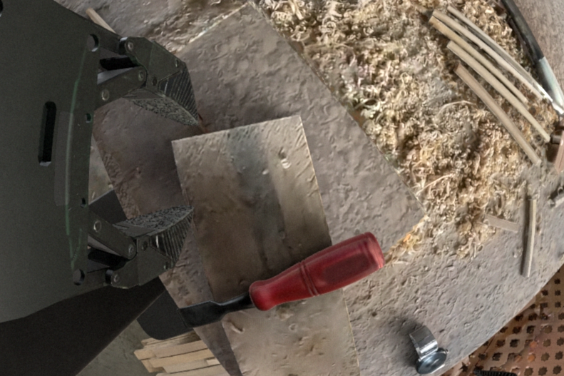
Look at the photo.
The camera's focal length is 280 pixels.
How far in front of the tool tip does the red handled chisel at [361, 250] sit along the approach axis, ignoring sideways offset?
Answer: I'd say 3.3 centimeters.
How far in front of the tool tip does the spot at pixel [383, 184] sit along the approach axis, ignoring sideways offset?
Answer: I'd say 9.5 centimeters.
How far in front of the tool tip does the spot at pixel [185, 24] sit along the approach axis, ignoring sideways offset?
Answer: I'd say 6.8 centimeters.
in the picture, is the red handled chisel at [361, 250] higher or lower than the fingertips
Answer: The red handled chisel at [361, 250] is lower in the picture.
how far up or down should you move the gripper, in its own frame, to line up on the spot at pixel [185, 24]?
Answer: You'd move 15.8 centimeters up.
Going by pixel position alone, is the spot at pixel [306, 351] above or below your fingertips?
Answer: In the camera image, the spot at pixel [306, 351] is below the fingertips.
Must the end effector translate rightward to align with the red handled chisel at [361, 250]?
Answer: yes
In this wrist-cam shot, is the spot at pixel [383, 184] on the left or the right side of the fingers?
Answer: Should be right.
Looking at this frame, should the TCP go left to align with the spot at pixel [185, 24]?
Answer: yes
